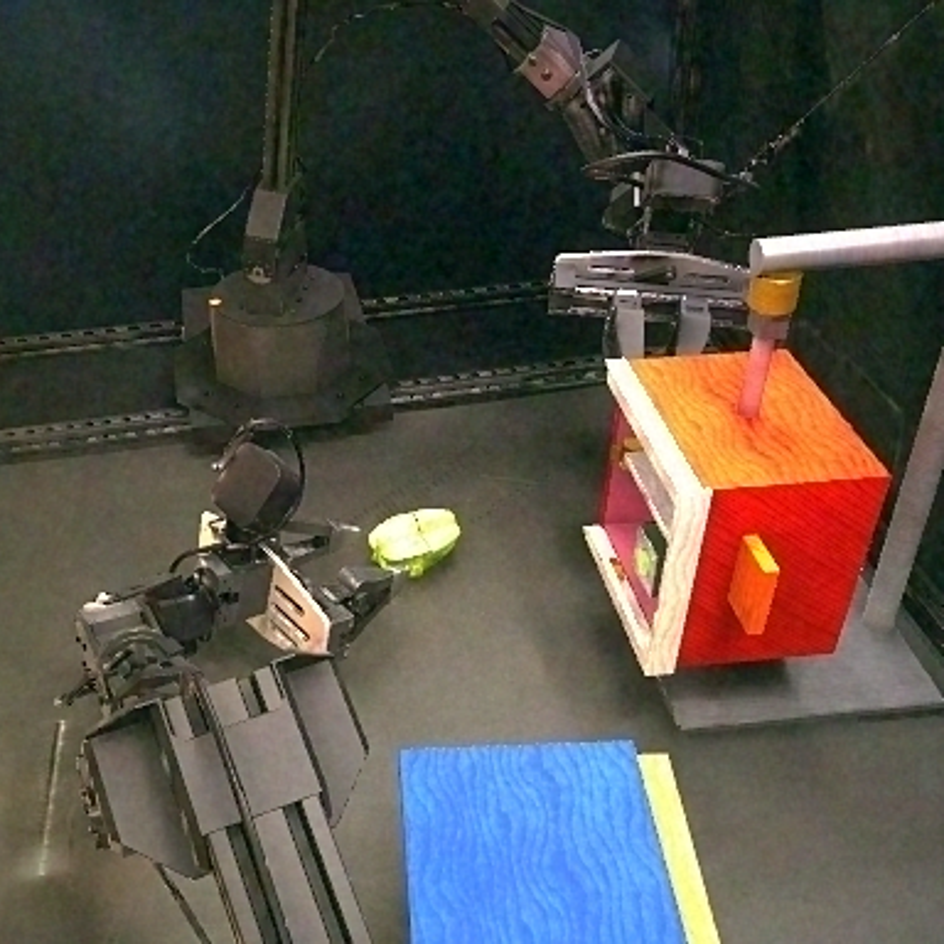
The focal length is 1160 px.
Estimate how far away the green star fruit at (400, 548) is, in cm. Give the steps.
Actual size ≈ 3.9 cm
Opposite edges: (376, 560), (422, 539)
Size in the image = √((422 - 376)² + (560 - 539)²) = 51 px
Depth = focal length · actual size / size in the image = 1160 · 3.9 / 51 = 88.7 cm
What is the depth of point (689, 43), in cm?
109.4
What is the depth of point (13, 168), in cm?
111.8
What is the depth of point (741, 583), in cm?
67.4
